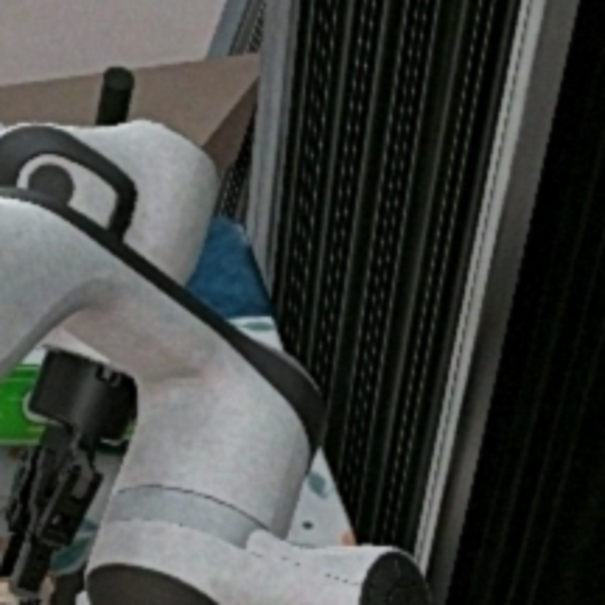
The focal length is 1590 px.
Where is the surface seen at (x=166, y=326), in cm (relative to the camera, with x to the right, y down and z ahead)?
(-6.7, 1.2, 78.6)

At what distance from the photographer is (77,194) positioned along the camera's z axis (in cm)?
108.8

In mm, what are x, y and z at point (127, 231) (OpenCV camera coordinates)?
(-123, -50, 1116)

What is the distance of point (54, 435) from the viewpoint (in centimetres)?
113.5

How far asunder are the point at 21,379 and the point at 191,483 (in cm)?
48.0

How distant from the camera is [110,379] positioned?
111.8 centimetres

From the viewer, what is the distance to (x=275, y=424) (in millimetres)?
825

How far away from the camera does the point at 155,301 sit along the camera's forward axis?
77.8 centimetres

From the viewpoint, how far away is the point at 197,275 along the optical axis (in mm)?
1486

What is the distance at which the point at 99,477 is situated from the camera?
1.080 m

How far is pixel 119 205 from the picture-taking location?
110.1cm

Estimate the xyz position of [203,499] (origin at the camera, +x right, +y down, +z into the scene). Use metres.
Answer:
(-0.050, 0.099, 0.789)

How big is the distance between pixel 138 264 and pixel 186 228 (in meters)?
0.365

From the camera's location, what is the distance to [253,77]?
82.67 inches
